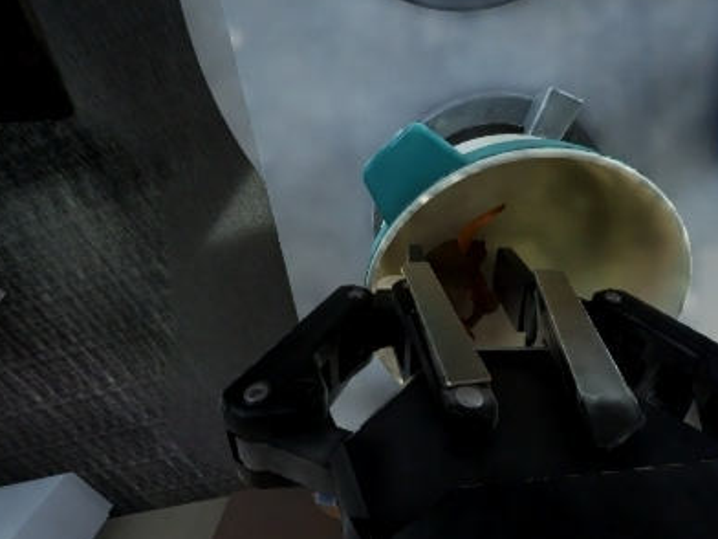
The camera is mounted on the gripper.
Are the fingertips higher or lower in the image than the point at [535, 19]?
lower

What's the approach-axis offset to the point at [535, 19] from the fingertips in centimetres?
4.6

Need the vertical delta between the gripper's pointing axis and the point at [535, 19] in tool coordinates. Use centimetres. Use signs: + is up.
10.4

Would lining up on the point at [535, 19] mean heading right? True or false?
true

